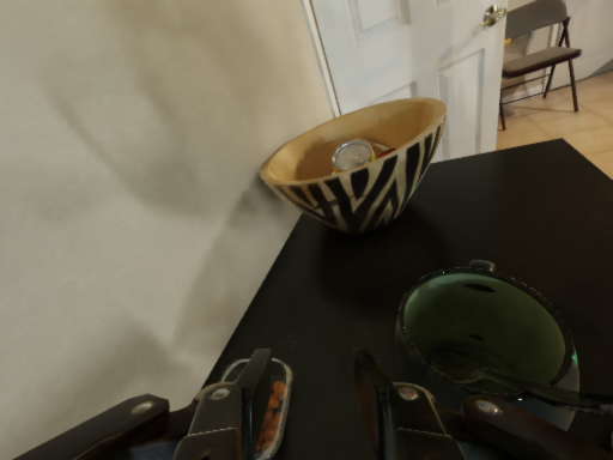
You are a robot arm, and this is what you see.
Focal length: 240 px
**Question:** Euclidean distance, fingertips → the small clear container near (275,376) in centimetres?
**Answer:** 20 cm

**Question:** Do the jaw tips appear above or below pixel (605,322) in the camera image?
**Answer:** below

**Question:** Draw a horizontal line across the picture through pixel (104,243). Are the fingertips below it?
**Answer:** yes

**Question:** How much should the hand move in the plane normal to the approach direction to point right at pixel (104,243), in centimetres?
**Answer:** left by 20 cm, up by 7 cm

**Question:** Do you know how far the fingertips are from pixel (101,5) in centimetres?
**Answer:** 38 cm

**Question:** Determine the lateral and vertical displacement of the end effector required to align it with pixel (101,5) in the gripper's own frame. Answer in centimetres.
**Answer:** left by 21 cm, up by 31 cm

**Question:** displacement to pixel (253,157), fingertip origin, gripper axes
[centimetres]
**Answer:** left by 10 cm, up by 23 cm, forward by 29 cm

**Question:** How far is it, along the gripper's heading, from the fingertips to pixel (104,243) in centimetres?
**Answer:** 11 cm

